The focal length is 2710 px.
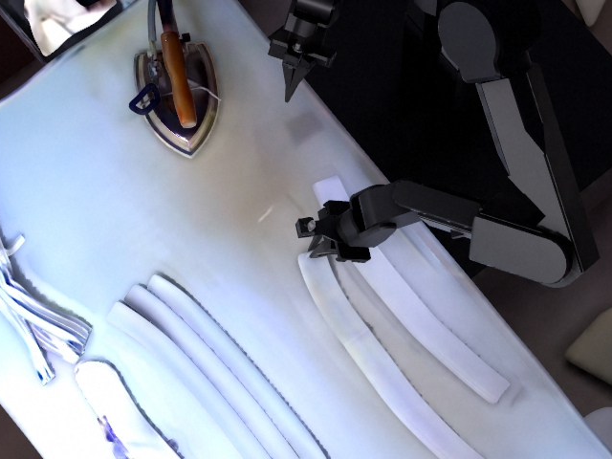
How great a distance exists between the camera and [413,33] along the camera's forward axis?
15.686ft

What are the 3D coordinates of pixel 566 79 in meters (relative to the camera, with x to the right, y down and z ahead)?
(0.488, -0.280, 5.074)

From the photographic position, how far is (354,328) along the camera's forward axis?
4411mm

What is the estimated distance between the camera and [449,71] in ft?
15.559

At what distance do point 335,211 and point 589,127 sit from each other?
85.4 centimetres

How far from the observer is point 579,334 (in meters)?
5.191

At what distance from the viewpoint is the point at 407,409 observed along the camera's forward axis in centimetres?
436.9

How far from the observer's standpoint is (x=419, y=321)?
4.413 metres

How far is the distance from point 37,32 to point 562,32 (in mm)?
1082

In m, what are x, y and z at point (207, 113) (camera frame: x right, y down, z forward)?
(-0.163, -0.193, 4.503)

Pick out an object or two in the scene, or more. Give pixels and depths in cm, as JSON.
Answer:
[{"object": "white fabric strip", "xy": [437, 440], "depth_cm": 435.3}]

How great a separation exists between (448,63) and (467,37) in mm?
648

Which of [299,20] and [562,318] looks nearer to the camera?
[299,20]

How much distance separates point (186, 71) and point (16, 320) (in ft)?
1.657

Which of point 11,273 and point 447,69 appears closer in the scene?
point 11,273

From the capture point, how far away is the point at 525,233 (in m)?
4.132

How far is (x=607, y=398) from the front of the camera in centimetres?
515.3

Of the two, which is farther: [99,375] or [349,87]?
[349,87]
